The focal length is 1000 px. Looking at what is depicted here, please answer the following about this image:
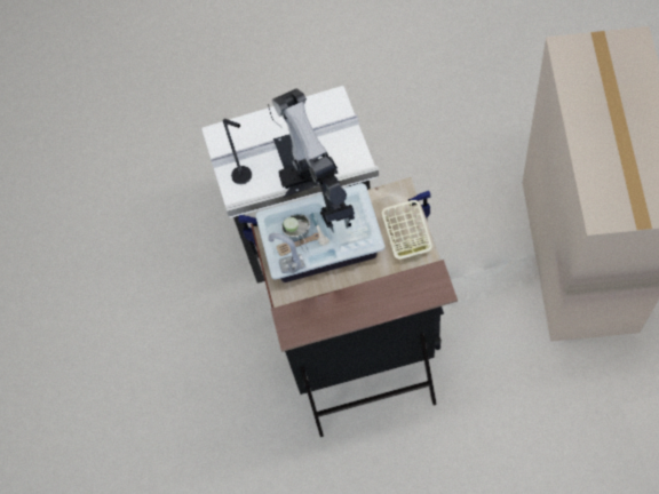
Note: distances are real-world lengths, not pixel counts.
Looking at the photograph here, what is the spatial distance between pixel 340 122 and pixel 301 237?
1.654ft

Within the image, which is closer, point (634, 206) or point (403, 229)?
point (634, 206)

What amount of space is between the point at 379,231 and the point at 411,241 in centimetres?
12.1

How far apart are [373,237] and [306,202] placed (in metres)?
0.272

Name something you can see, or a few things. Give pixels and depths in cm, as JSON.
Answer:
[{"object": "yellow dish rack", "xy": [417, 249], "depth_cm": 344.2}]

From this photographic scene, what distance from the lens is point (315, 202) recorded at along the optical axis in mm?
3470

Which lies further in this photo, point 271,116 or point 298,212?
point 271,116

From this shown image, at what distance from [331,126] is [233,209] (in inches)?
18.84

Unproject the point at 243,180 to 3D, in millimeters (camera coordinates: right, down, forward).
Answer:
(-313, -242, 3641)

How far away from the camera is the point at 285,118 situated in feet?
10.758

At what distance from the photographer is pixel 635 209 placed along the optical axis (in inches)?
124.74

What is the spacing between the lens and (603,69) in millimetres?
3419

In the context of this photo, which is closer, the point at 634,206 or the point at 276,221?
the point at 634,206

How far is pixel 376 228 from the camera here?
3403 millimetres

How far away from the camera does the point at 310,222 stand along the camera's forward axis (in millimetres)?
3501

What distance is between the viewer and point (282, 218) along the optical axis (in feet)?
11.480

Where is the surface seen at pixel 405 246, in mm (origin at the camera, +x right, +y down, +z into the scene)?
(261, -2, 3446)

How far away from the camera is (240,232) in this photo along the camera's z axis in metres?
3.866
